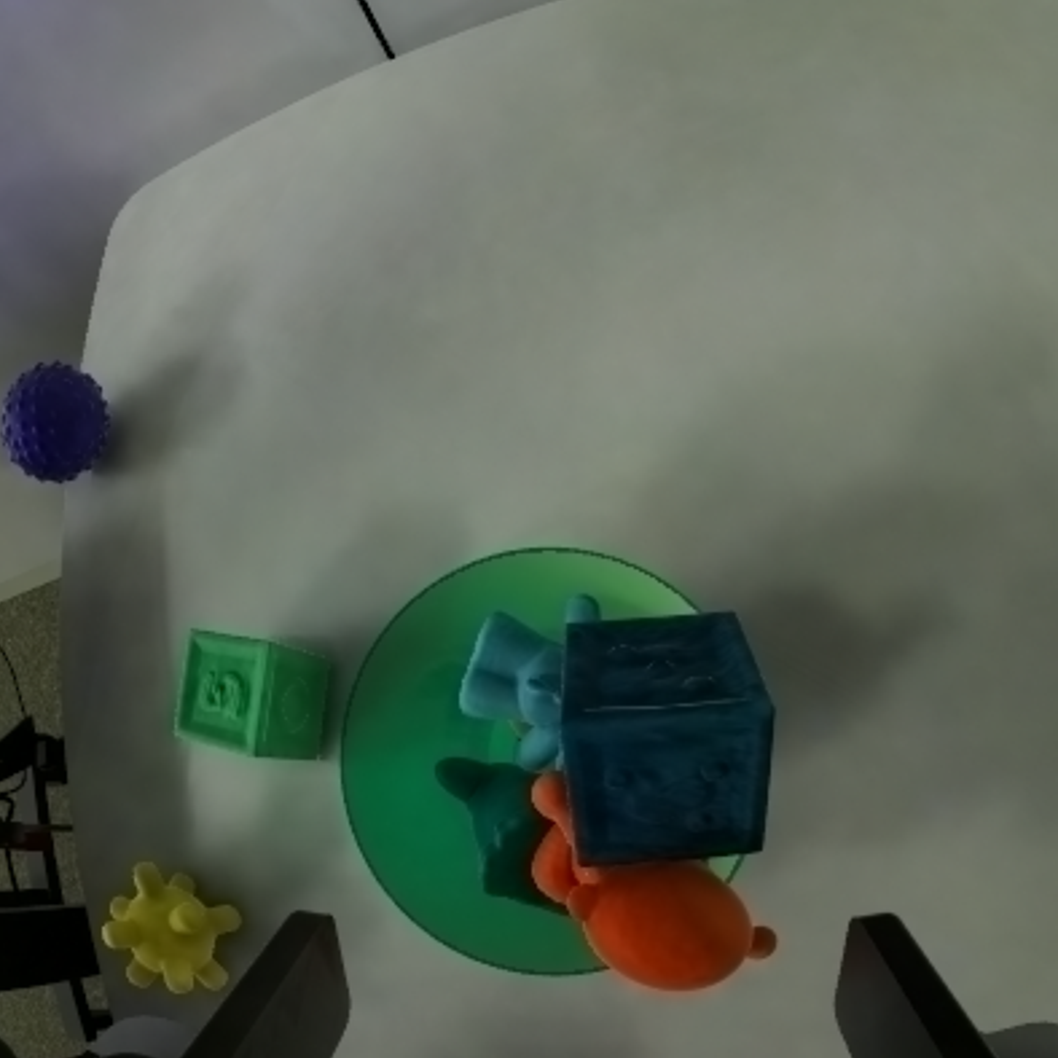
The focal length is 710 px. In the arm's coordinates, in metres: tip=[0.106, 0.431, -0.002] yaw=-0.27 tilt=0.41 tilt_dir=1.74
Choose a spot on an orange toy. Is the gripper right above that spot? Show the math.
Orange toy: pixel (669, 933)
Going straight down, the gripper lands at: (662, 858)
Error right in the image ≈ 0.003 m
Error up in the image ≈ -0.019 m
Image right, in the arm's axes = (cos(yaw), sin(yaw)) = (cos(-0.27), sin(-0.27)) = (0.964, -0.267)
Image up, in the arm's axes = (-sin(yaw), cos(yaw)) = (0.267, 0.964)
Move = error right × image right + error up × image up = 0.003 × (0.964, -0.267) + (-0.019) × (0.267, 0.964) = (-0.002, -0.019) m
New position = tip + move = (0.106, 0.431) + (-0.002, -0.019) = (0.104, 0.412) m
Distance to move = √((-0.002)² + (-0.019)²) = 0.019 m
Lined up (within 0.02 m)? 0.019 < 0.02, so yes
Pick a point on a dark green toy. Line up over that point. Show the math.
Dark green toy: pixel (498, 788)
Going straight down, the gripper lands at: (662, 858)
Error right in the image ≈ -0.068 m
Error up in the image ≈ 0.016 m
Image right, in the arm's axes = (cos(yaw), sin(yaw)) = (cos(-0.27), sin(-0.27)) = (0.964, -0.267)
Image up, in the arm's axes = (-sin(yaw), cos(yaw)) = (0.267, 0.964)
Move = error right × image right + error up × image up = -0.068 × (0.964, -0.267) + 0.016 × (0.267, 0.964) = (-0.061, 0.034) m
New position = tip + move = (0.106, 0.431) + (-0.061, 0.034) = (0.045, 0.465) m
Distance to move = √((-0.061)² + 0.034²) = 0.070 m
Lined up before moving (within 0.02 m)? 0.070 ≥ 0.02, so no
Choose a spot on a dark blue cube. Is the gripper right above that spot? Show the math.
Dark blue cube: pixel (648, 777)
Going straight down, the gripper lands at: (662, 858)
Error right in the image ≈ -0.002 m
Error up in the image ≈ 0.024 m
Image right, in the arm's axes = (cos(yaw), sin(yaw)) = (cos(-0.27), sin(-0.27)) = (0.964, -0.267)
Image up, in the arm's axes = (-sin(yaw), cos(yaw)) = (0.267, 0.964)
Move = error right × image right + error up × image up = -0.002 × (0.964, -0.267) + 0.024 × (0.267, 0.964) = (0.004, 0.024) m
New position = tip + move = (0.106, 0.431) + (0.004, 0.024) = (0.110, 0.455) m
Distance to move = √(0.004² + 0.024²) = 0.024 m
Lined up (within 0.02 m)? 0.024 ≥ 0.02, so no
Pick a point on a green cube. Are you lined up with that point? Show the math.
Green cube: pixel (213, 710)
Going straight down, the gripper lands at: (662, 858)
Error right in the image ≈ -0.214 m
Error up in the image ≈ 0.038 m
Image right, in the arm's axes = (cos(yaw), sin(yaw)) = (cos(-0.27), sin(-0.27)) = (0.964, -0.267)
Image up, in the arm's axes = (-sin(yaw), cos(yaw)) = (0.267, 0.964)
Move = error right × image right + error up × image up = -0.214 × (0.964, -0.267) + 0.038 × (0.267, 0.964) = (-0.196, 0.094) m
New position = tip + move = (0.106, 0.431) + (-0.196, 0.094) = (-0.090, 0.525) m
Distance to move = √((-0.196)² + 0.094²) = 0.217 m
Lined up (within 0.02 m)? 0.217 ≥ 0.02, so no
